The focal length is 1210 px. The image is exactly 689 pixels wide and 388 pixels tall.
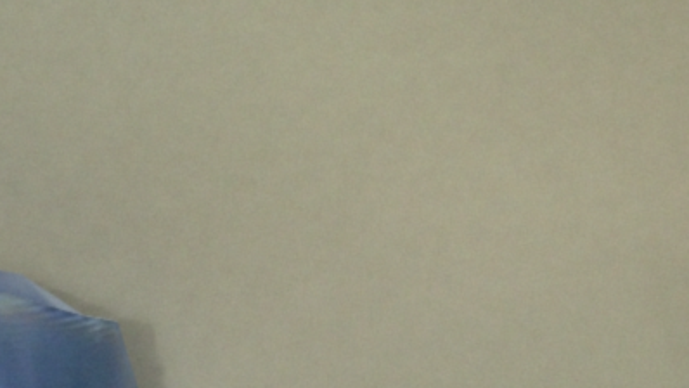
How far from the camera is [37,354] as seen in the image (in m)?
0.379

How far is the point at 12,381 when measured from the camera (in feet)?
1.224

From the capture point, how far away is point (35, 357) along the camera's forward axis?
0.379 m

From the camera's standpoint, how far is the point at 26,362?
377 mm

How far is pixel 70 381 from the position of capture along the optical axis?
37.8 centimetres

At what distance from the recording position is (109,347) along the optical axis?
390 millimetres

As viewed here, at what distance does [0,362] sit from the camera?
375mm
